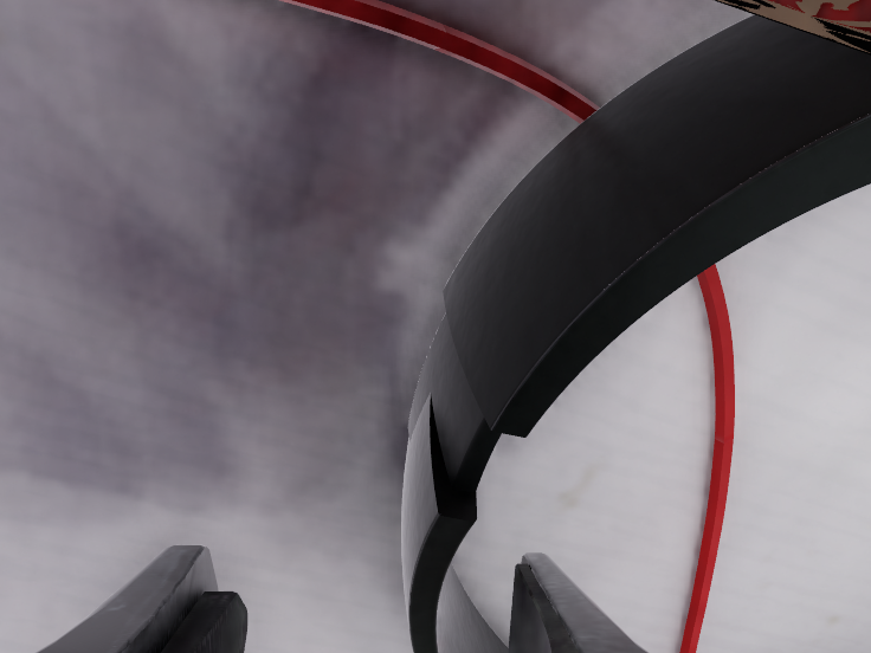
The forward distance from the fingertips along the gripper's pointing direction to the spot at pixel column 741, row 453 is 1.1 in.
For the fingertips to be even with the spot at pixel column 231, row 72, the arm must advance 1.0 in.
